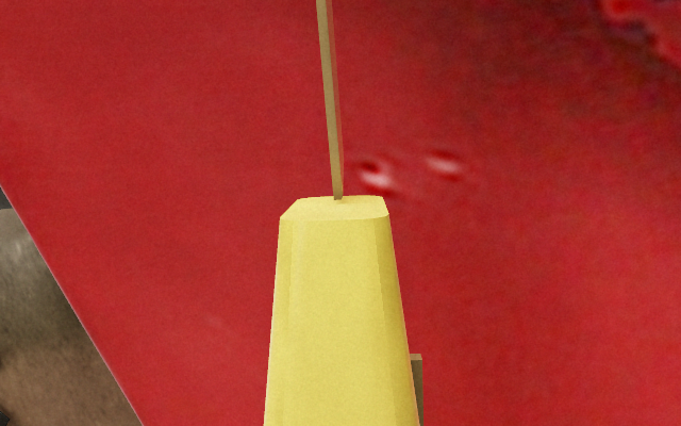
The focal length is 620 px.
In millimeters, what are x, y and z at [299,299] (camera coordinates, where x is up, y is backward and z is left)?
(-8, -54, 4)

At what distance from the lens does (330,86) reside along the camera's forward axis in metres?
0.066

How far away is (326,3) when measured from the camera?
6.5 cm

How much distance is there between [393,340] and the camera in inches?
2.15

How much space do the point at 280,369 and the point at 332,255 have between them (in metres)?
0.011

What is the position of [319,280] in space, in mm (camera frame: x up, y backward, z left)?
(-6, -54, 2)

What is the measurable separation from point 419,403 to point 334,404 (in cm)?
1.6

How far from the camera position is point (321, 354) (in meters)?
0.054

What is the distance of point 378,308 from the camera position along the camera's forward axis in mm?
54

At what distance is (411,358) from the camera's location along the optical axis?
0.067 m

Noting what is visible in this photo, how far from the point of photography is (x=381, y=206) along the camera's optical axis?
0.064 metres

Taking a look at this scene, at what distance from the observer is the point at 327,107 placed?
6.7 cm

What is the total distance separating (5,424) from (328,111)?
1131 millimetres

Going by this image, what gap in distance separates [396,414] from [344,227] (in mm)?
17

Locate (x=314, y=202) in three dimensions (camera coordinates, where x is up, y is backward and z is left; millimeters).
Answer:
(1, -69, 3)

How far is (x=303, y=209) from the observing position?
0.063 m
